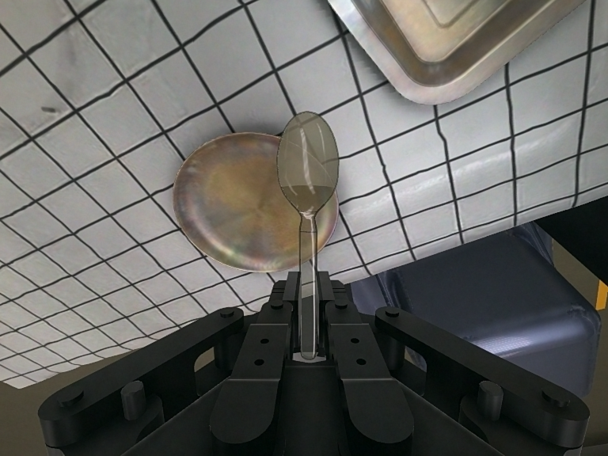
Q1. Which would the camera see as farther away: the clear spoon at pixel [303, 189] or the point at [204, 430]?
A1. clear spoon at pixel [303, 189]

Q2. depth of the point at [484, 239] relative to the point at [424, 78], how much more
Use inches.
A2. 10.2

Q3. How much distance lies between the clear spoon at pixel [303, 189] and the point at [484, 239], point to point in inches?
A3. 16.0

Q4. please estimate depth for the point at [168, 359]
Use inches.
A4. 3.2

